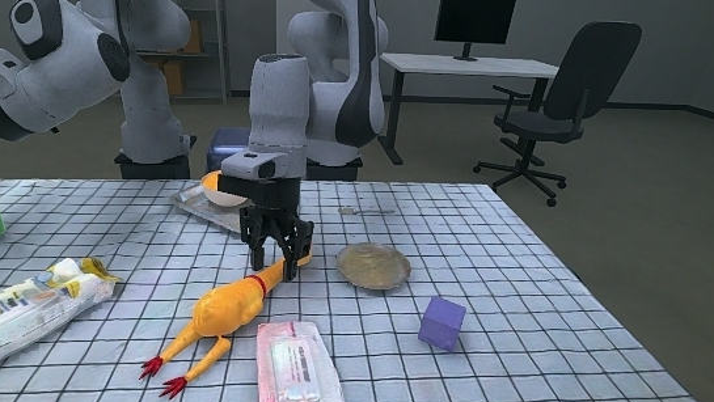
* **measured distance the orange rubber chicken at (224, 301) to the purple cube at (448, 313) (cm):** 30.9
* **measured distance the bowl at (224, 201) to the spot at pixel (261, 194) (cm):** 32.8
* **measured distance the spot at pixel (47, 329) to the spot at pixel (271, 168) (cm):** 36.9
